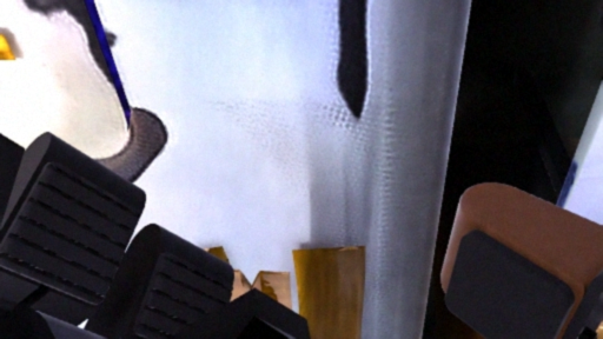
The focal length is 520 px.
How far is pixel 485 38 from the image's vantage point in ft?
3.097

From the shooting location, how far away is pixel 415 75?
17.0 centimetres

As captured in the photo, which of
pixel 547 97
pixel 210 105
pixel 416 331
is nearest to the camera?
pixel 210 105

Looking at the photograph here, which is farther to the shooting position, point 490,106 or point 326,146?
point 490,106

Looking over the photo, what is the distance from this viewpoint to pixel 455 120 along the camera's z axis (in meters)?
1.068

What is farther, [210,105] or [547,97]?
[547,97]

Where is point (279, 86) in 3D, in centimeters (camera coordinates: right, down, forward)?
(-0.7, -2.8, 17.6)

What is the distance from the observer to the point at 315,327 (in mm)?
260

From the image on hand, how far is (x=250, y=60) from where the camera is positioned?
0.171 meters

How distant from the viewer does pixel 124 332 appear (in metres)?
0.103

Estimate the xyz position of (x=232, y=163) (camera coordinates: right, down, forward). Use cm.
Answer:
(-2.7, -0.3, 20.1)

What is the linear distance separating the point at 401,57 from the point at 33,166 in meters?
0.113

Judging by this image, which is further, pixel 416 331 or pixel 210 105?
pixel 416 331

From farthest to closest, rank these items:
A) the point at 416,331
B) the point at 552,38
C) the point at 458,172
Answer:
the point at 458,172, the point at 552,38, the point at 416,331

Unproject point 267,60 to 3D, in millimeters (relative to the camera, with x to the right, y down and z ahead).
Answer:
(-11, -36, 170)

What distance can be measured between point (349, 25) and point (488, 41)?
34.45 inches

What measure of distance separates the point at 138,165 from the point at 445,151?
0.123m

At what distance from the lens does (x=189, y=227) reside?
229mm

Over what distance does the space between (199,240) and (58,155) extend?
142mm

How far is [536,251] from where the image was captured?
0.091 metres

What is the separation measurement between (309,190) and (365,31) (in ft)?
0.234

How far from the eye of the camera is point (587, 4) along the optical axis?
34.84 inches

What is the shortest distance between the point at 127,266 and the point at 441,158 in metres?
0.133
